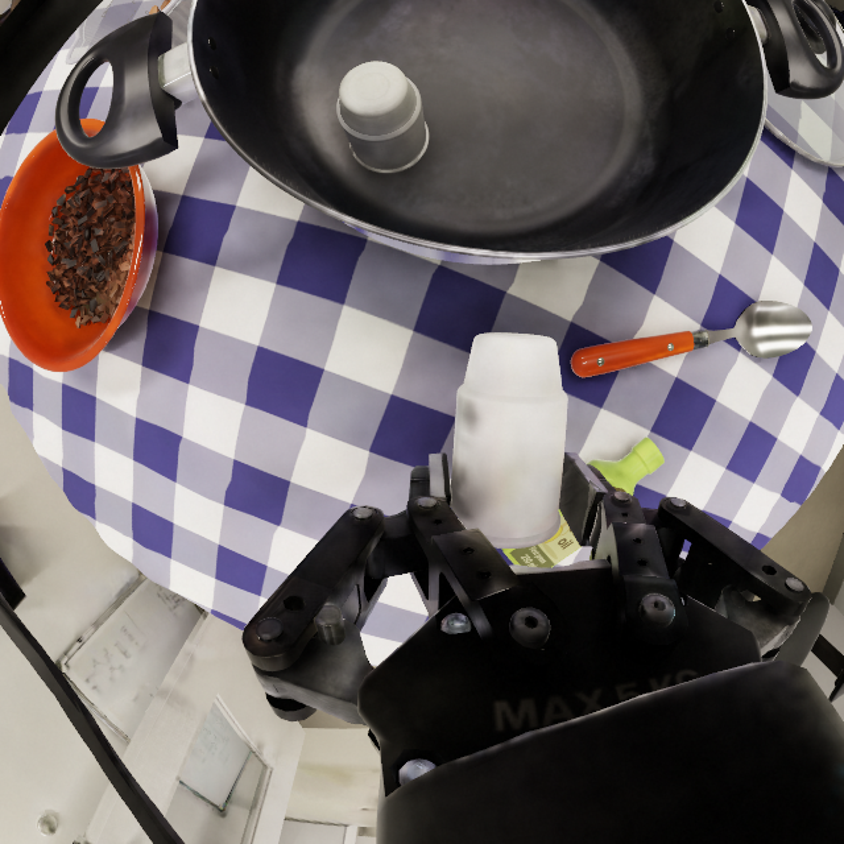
Input: For alignment with the red-handled spoon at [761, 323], how should the TCP move sideways and vertically in the tool frame (cm)?
Output: right by 21.0 cm, up by 6.6 cm
Input: Say whether the red bowl at [38, 313] is left of the gripper.
Output: yep
Input: Before approaching the capped shaker at [389, 104], how far must I move horizontally and vertically to be lined up (cm)?
Output: left by 4.5 cm, up by 15.2 cm
Input: Before grasping, in my camera's picture, do I need to go up or down to point straight at the red bowl at [38, 313]?
Output: up
Input: How far should I advance the hand so its fingertips are level with the capped shaker at [389, 104] (cm)?
Output: 2.1 cm
Input: How far is it, along the gripper's heading, from the fingertips to the red bowl at [38, 313] (cm)?
Output: 6.8 cm
